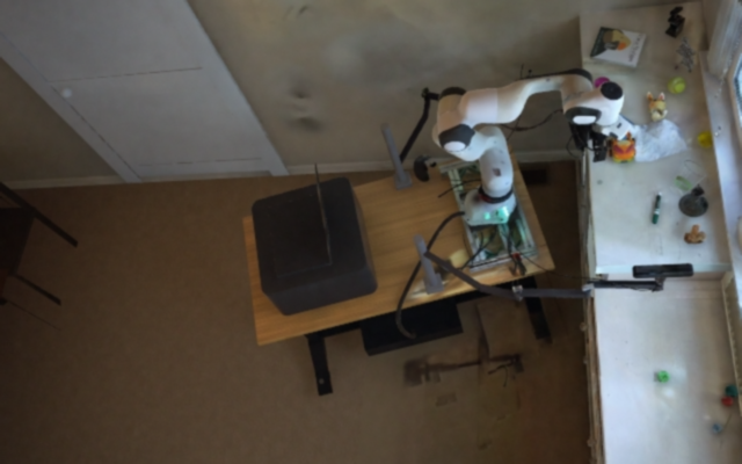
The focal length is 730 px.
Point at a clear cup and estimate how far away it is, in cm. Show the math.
Position in the image: (689, 168)
Opposite edges: (673, 191), (699, 164)
Apparent size = sqrt((699 - 673)^2 + (191 - 164)^2) = 37 px
Physical size ≈ 12.5 cm
Depth = focal length * physical size / apparent size = 730 * 12.5 / 37 = 246.6 cm
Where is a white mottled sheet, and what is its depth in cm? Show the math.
Position in the image: (660, 145)
Opposite edges: (655, 121), (661, 157)
Apparent size = sqrt((661 - 655)^2 + (157 - 121)^2) = 36 px
Physical size ≈ 14.1 cm
Depth = focal length * physical size / apparent size = 730 * 14.1 / 36 = 285.9 cm
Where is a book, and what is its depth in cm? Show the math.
Position in the image: (606, 38)
Opposite edges: (594, 42), (641, 51)
Apparent size = sqrt((641 - 594)^2 + (51 - 42)^2) = 48 px
Physical size ≈ 18.3 cm
Depth = focal length * physical size / apparent size = 730 * 18.3 / 48 = 278.3 cm
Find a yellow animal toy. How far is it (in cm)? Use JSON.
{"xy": [657, 107], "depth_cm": 273.4}
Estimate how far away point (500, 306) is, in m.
3.69
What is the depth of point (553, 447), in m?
3.33
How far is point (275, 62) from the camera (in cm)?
349.2
